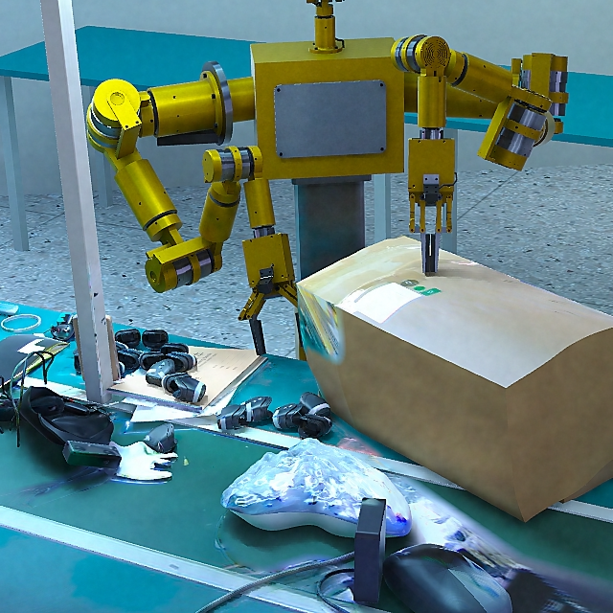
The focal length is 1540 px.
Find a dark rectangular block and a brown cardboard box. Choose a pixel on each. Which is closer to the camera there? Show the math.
Dark rectangular block: at (369, 543), depth ≈ 230.0 cm
Brown cardboard box: at (459, 335), depth ≈ 256.3 cm
Depths: 230.0 < 256.3
Closer to the camera: dark rectangular block
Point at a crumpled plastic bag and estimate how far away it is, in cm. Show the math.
Position in the image: (281, 504)
Edges: (235, 479), (401, 494)
Apparent span = √((401 − 235)² + (494 − 479)²) = 167 px
Actual span ≈ 28.2 cm
Distance from the camera = focal length × actual span ÷ apparent span = 1540 × 28.2 ÷ 167 = 260.0 cm
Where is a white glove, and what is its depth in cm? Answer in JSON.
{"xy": [134, 461], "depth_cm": 276.4}
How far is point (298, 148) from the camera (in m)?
3.188
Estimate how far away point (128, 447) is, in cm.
280.1
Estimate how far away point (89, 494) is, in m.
2.680
